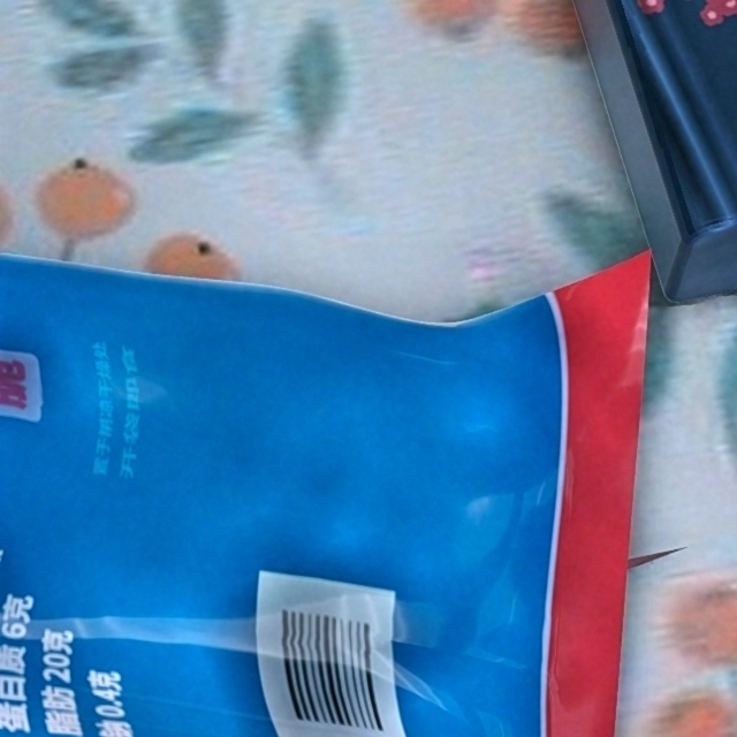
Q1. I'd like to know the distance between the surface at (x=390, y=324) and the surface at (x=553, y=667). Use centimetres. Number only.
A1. 7.9

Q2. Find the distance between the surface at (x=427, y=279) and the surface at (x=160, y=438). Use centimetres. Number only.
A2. 8.1

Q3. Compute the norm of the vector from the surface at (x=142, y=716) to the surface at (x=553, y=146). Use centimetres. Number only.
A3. 16.5

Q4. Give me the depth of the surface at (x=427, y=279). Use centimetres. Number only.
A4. 56.2

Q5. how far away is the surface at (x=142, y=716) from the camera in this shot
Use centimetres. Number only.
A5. 50.0

